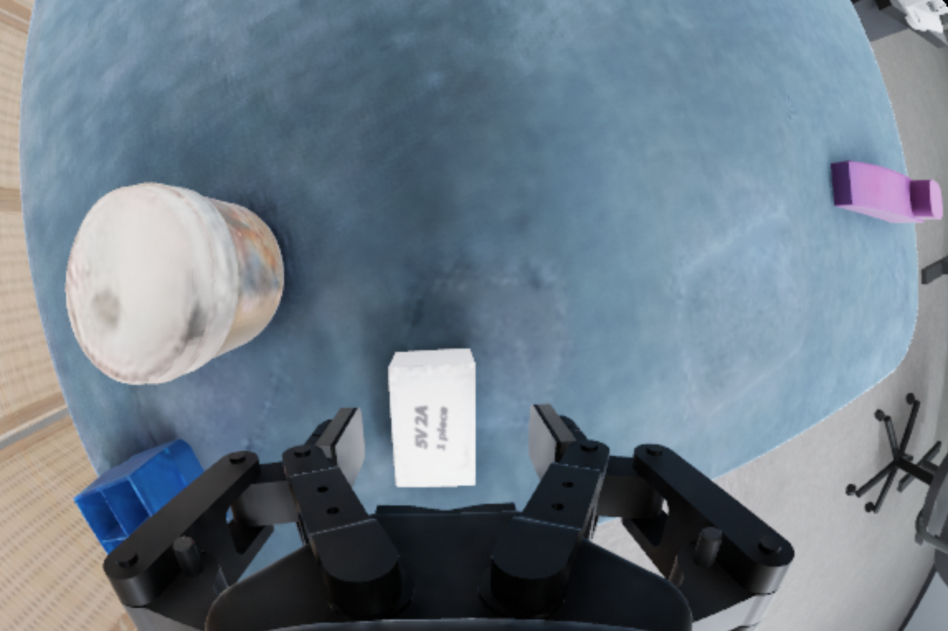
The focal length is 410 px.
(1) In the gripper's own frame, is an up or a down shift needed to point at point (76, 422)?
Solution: down
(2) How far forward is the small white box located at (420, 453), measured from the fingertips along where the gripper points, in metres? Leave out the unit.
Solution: 0.020
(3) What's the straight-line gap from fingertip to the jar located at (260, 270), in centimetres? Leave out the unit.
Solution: 9.7
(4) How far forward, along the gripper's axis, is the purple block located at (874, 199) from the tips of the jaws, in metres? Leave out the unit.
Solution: 0.028
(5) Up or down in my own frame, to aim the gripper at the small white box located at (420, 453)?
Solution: down
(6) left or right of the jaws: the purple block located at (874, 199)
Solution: right
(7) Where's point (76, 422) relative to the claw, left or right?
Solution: left
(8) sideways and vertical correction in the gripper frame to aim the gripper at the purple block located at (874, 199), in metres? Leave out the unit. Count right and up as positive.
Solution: (0.287, 0.128)
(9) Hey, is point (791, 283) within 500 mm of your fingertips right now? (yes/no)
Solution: Yes.
